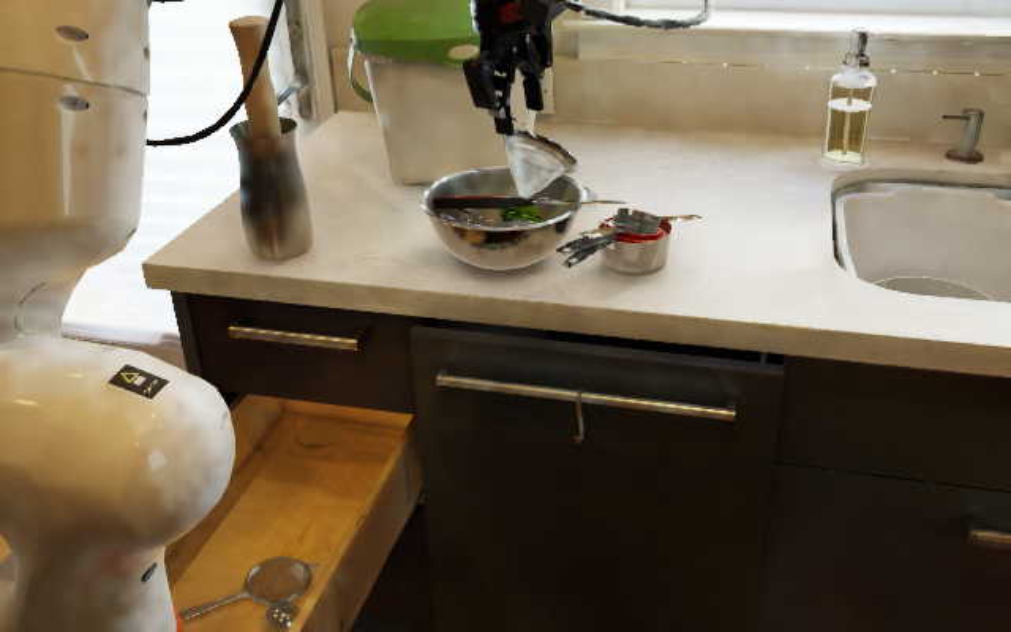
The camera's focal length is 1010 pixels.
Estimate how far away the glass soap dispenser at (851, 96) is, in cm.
137.7
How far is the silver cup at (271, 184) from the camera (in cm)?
125.4
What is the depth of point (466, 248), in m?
1.155
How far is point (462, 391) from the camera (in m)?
1.175
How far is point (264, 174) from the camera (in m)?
1.187
